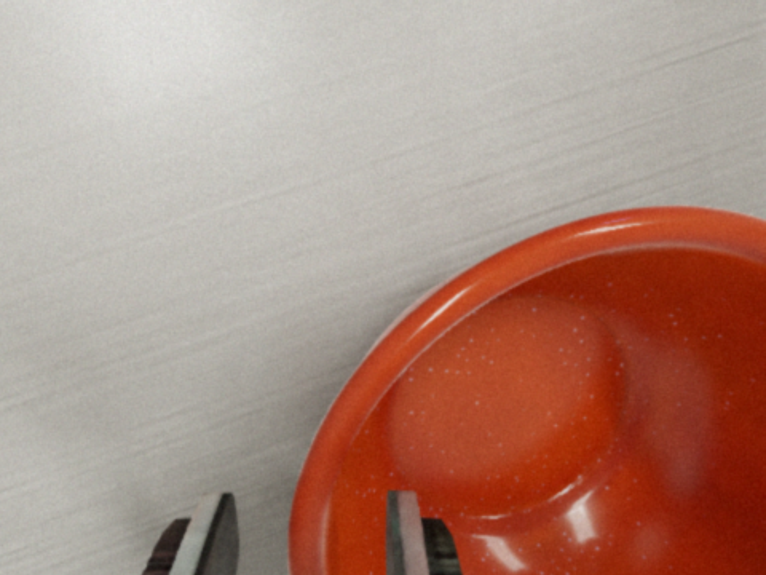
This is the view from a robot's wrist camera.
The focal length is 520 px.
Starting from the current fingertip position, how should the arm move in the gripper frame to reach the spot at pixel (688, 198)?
The TCP reaches the spot at pixel (688, 198) after a tool-frame translation of 12.2 cm right, 6.2 cm up and 7.9 cm forward.

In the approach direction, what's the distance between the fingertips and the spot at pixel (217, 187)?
The spot at pixel (217, 187) lies ahead of the gripper tips, along the gripper axis, by 5.1 cm.

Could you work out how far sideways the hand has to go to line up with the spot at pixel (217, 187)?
The left/right gap between the gripper fingers and the spot at pixel (217, 187) measures 2.8 cm left.

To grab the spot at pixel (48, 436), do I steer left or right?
To center on the spot at pixel (48, 436), the arm must translate left.

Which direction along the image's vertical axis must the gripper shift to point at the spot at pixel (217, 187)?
For pointing at the spot at pixel (217, 187), the required shift in the wrist image is up.

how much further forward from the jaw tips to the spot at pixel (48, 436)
The fingertips would draw level with the spot at pixel (48, 436) after a forward move of 3.9 cm.

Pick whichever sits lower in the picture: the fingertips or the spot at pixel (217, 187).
In the picture, the fingertips appear lower than the spot at pixel (217, 187).

